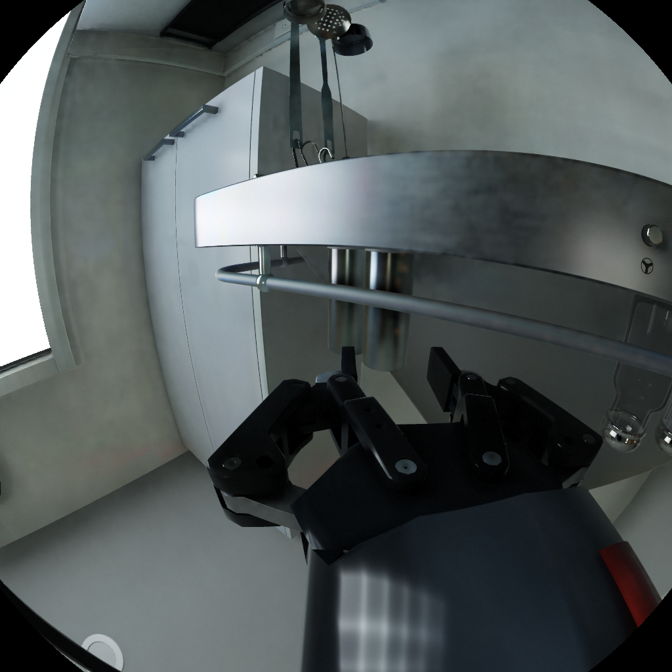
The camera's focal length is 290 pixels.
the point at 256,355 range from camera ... 0.492m
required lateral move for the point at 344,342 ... Left
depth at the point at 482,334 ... 0.230m
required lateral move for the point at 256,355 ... Left
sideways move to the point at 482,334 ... Right: 0.094m
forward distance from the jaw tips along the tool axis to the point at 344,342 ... 0.042m
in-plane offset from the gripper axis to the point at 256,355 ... Left: 0.176m / down: 0.131m
